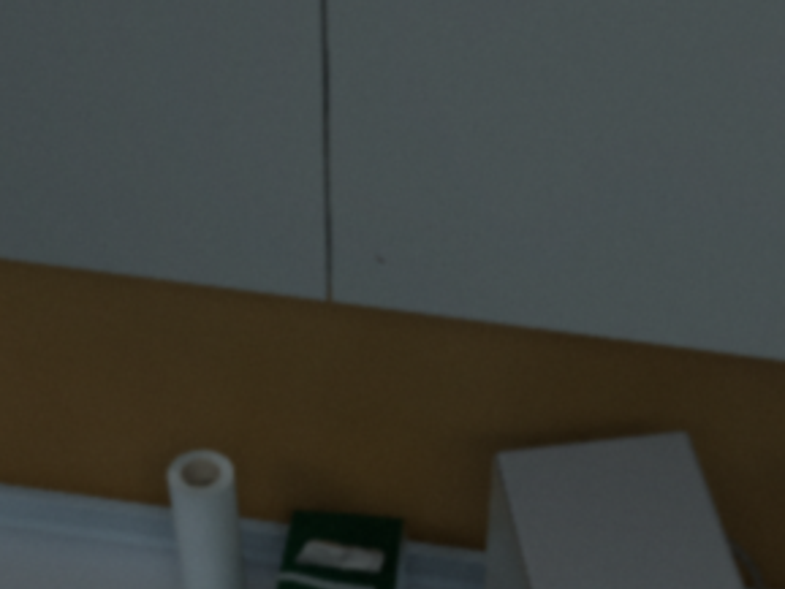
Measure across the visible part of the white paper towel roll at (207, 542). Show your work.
Physical size ≈ 6.5 cm
Opposite edges: (176, 546), (241, 538)
Apparent size = √((241 − 176)² + (546 − 538)²) = 65 px
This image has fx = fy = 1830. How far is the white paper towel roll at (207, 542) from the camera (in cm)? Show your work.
Distance = focal length × physical size ÷ apparent size = 1830 × 6.5 ÷ 65 = 183.0 cm
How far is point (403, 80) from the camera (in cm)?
115.2
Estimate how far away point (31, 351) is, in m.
1.83
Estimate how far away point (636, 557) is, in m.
1.49
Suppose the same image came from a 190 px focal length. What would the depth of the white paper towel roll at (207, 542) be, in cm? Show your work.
Distance = focal length × physical size ÷ apparent size = 190 × 6.5 ÷ 65 = 19.0 cm
